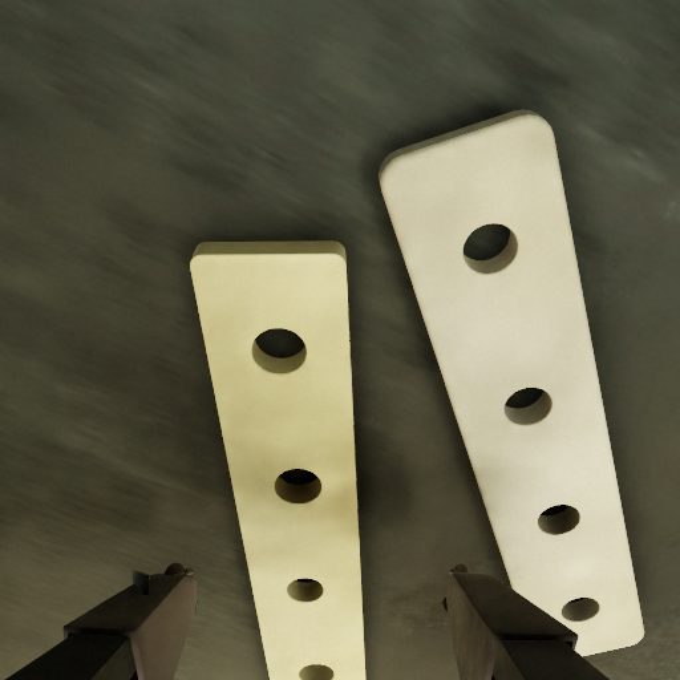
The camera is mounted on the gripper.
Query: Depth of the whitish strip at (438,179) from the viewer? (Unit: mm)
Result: I'd estimate 111 mm.
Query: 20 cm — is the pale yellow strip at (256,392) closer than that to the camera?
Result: yes
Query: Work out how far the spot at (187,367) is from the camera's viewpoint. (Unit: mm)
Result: I'd say 139 mm.
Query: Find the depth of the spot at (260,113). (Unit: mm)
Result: Close to 112 mm.
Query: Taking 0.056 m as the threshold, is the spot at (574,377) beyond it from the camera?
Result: yes
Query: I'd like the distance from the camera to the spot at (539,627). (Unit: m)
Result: Around 0.115 m.
